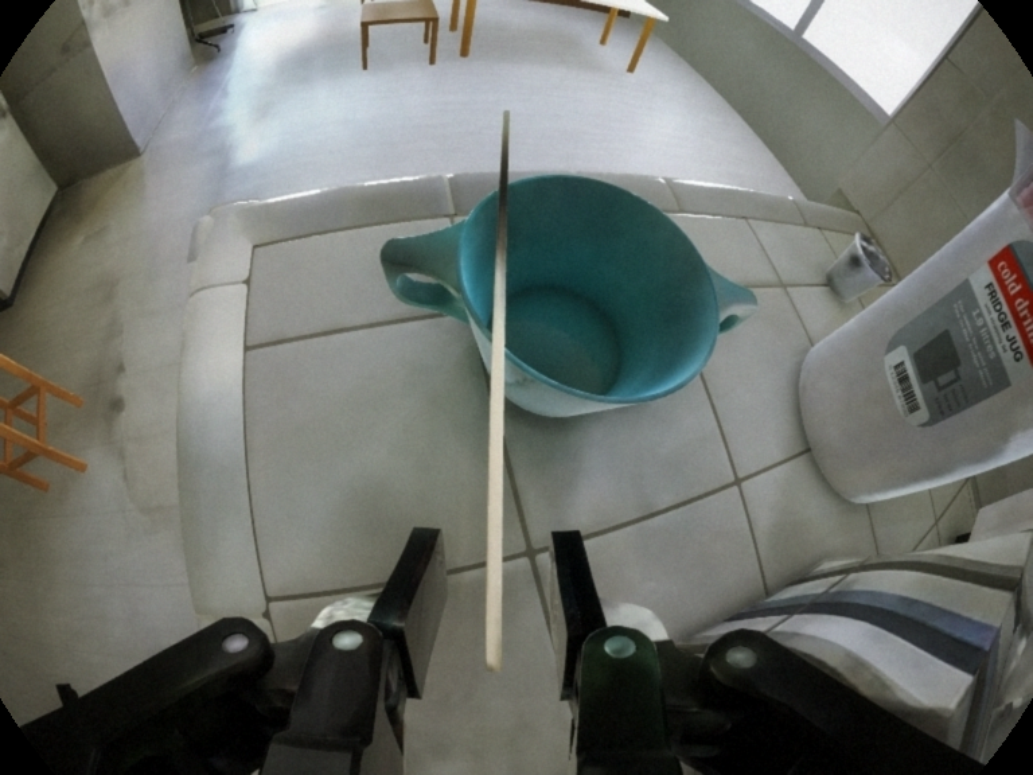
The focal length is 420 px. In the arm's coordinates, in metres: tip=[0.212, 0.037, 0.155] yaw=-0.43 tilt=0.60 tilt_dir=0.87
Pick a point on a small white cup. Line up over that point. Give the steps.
Small white cup: pixel (849, 271)
Spot straight below the gripper: (475, 554)
Error right in the image ≈ 0.269 m
Error up in the image ≈ 0.176 m
Image right, in the arm's axes = (cos(yaw), sin(yaw)) = (cos(-0.43), sin(-0.43)) = (0.909, -0.417)
Image up, in the arm's axes = (-sin(yaw), cos(yaw)) = (0.417, 0.909)
Move = error right × image right + error up × image up = 0.269 × (0.909, -0.417) + 0.176 × (0.417, 0.909) = (0.318, 0.048) m
Target = tip + move = (0.212, 0.037) + (0.318, 0.048) = (0.530, 0.085) m
Length of the move = √(0.318² + 0.048²) = 0.322 m
Lined up to begin with (within 0.02 m)? 0.322 ≥ 0.02, so no
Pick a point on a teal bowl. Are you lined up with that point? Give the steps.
Teal bowl: pixel (635, 284)
Spot straight below the gripper: (475, 554)
Error right in the image ≈ 0.064 m
Error up in the image ≈ 0.113 m
Image right, in the arm's axes = (cos(yaw), sin(yaw)) = (cos(-0.43), sin(-0.43)) = (0.909, -0.417)
Image up, in the arm's axes = (-sin(yaw), cos(yaw)) = (0.417, 0.909)
Move = error right × image right + error up × image up = 0.064 × (0.909, -0.417) + 0.113 × (0.417, 0.909) = (0.105, 0.076) m
Target = tip + move = (0.212, 0.037) + (0.105, 0.076) = (0.317, 0.113) m
Length of the move = √(0.105² + 0.076²) = 0.130 m
Lined up (within 0.02 m)? 0.130 ≥ 0.02, so no
